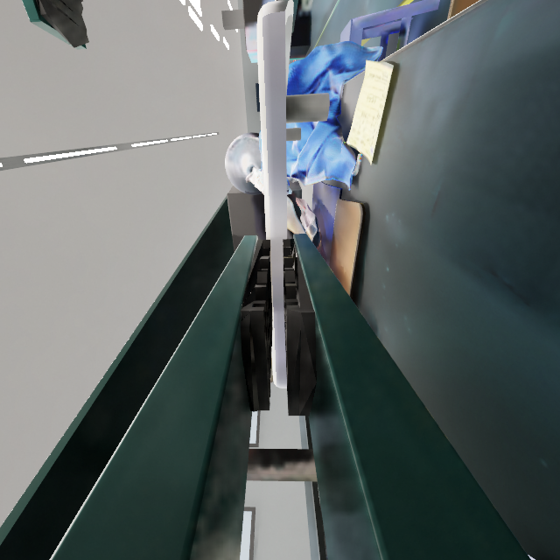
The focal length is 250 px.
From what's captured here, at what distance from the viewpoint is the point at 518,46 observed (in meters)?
0.157

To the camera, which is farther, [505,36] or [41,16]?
[505,36]

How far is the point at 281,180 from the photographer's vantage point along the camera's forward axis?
64mm

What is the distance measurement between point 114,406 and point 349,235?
0.680 meters

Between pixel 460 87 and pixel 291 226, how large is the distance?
0.945 feet

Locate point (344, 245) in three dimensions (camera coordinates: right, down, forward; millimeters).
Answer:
(116, -63, 470)

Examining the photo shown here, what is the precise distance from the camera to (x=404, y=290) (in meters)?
0.288

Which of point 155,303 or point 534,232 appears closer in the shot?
point 534,232

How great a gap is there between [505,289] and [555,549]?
5.46 inches

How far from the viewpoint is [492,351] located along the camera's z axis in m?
0.174

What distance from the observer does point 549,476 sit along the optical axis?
0.138m

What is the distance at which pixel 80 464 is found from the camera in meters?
0.477

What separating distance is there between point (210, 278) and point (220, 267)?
0.306 meters

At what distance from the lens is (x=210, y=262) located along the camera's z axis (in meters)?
1.528

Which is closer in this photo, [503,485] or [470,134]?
[503,485]

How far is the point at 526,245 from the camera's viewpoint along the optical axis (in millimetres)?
151

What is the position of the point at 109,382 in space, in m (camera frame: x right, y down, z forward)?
(-0.419, 0.252, 0.577)
